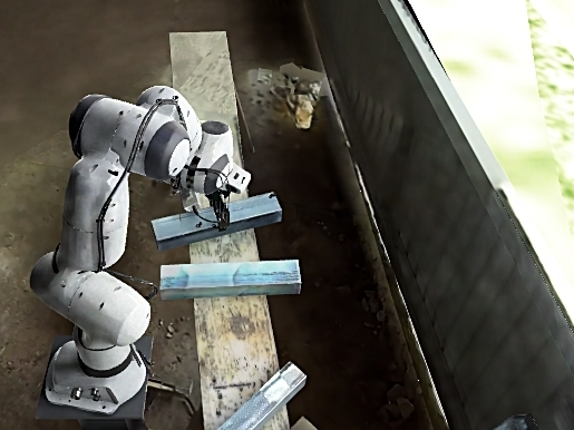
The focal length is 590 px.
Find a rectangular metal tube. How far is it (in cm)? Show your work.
Pixel: (214, 279)
Edge pixels: (160, 282), (299, 276)
Size in the image = √((299 − 160)² + (282 − 276)²) = 139 px
Actual size ≈ 35.6 cm
Distance from the camera = focal length × actual size / size in the image = 590 × 35.6 / 139 = 151.1 cm
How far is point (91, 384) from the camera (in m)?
1.272
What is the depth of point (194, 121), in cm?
113.8
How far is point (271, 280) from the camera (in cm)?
152.3
